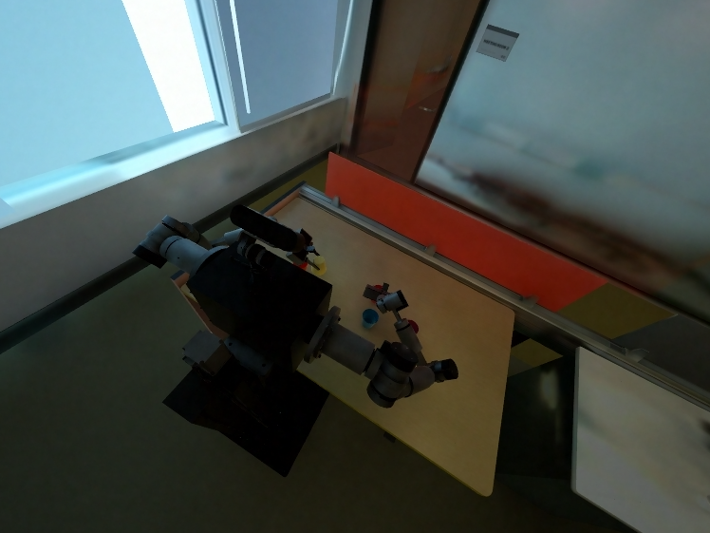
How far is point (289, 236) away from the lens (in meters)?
0.474

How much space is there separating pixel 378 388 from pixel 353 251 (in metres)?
0.981

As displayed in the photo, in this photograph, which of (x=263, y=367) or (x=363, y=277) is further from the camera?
(x=363, y=277)

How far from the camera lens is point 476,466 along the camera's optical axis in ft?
3.132

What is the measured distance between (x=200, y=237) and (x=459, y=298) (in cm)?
128.8

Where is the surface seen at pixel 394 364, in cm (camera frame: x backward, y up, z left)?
(-56.9, -22.2, -9.0)

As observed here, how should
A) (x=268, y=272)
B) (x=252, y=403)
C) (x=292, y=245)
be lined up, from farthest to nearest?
(x=252, y=403) > (x=268, y=272) > (x=292, y=245)

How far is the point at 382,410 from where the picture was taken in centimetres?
101.0

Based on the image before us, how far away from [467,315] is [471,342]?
0.490ft

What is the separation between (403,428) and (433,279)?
78.4 centimetres

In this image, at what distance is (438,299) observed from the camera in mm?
1385

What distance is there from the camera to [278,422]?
1267mm

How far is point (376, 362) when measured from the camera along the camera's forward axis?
0.583m

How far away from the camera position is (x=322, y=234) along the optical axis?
1532 mm

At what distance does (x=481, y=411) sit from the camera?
42.27 inches

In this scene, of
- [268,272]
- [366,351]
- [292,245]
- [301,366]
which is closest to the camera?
[292,245]

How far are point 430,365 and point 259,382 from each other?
1.779 feet

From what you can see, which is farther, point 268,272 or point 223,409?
point 223,409

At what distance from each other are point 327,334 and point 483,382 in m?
0.932

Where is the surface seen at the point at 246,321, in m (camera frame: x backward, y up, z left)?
(-0.547, -0.121, 0.239)

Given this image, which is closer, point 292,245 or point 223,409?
point 292,245

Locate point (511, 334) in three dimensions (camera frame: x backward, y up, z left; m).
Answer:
(-1.330, -0.362, -0.829)

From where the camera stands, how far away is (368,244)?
154.6cm
